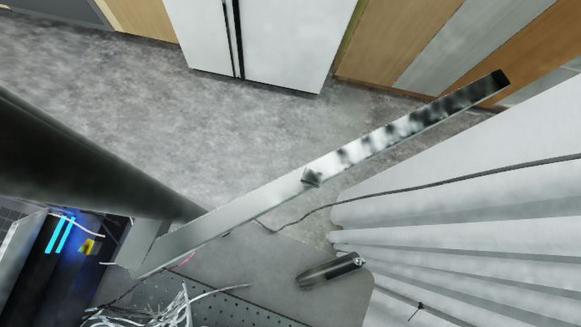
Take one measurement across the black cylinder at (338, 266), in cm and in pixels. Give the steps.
Actual span ~ 15.0 cm
Edge pixels: (297, 282), (362, 257)
Apparent span = sqrt((362 - 297)**2 + (282 - 257)**2) = 70 px
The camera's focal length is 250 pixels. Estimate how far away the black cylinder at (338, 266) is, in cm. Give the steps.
Distance from the camera = focal length * actual span / apparent span = 250 * 15.0 / 70 = 53.6 cm
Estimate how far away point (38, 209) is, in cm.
44.6
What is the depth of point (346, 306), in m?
0.575
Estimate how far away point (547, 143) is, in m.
0.443
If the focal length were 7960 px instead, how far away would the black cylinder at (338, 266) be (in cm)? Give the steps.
Distance from the camera = focal length * actual span / apparent span = 7960 * 15.0 / 70 = 1705.7 cm
